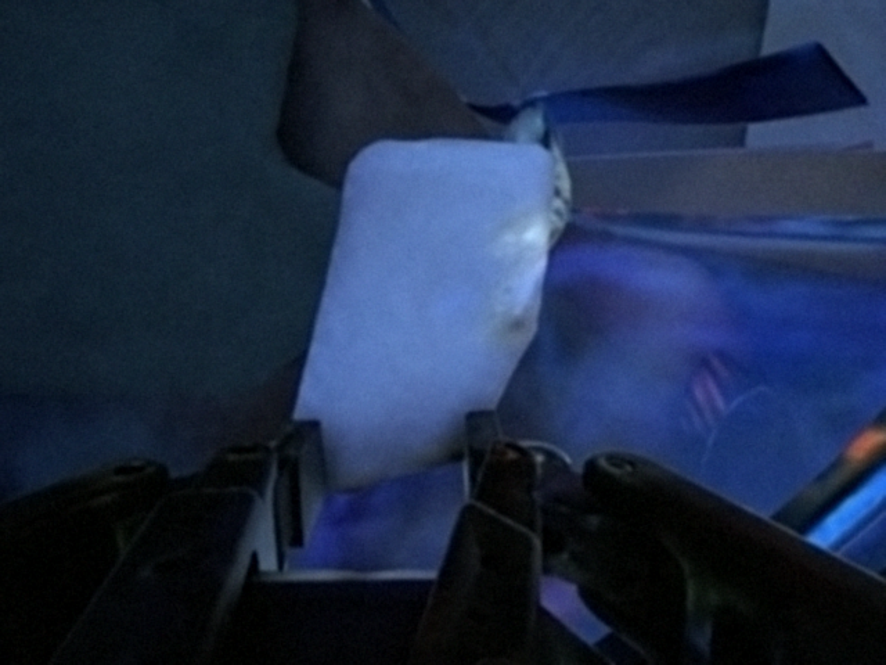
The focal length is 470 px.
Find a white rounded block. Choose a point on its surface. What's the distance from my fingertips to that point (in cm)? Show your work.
Where the fingertips would meet: at (401, 429), depth ≈ 13.5 cm
White rounded block: at (407, 345), depth ≈ 11.1 cm
Ahead = object depth - fingertip depth = 11.1 - 13.5 = -2.4 cm
Right of the fingertips ≈ 0.4 cm
Down from the fingertips ≈ -2.4 cm
Distance = √(ahead² + right² + down²) = √((-2.4)² + 0.4² + (-2.4)²) = 3.4 cm
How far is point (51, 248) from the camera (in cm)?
18.2
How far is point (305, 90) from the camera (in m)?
0.22
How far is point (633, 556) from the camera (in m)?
0.08
